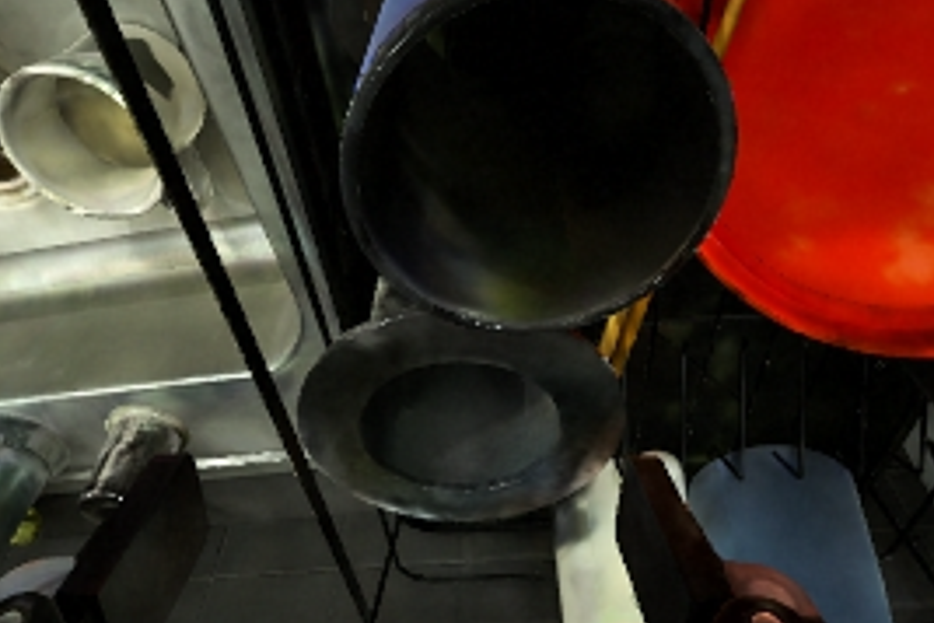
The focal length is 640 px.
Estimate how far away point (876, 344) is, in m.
0.21
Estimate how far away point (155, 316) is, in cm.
45.0
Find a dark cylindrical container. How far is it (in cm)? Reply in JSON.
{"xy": [498, 180], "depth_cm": 16.6}
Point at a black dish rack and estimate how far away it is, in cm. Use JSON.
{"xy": [92, 12], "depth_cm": 13.3}
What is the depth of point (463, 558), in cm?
44.7
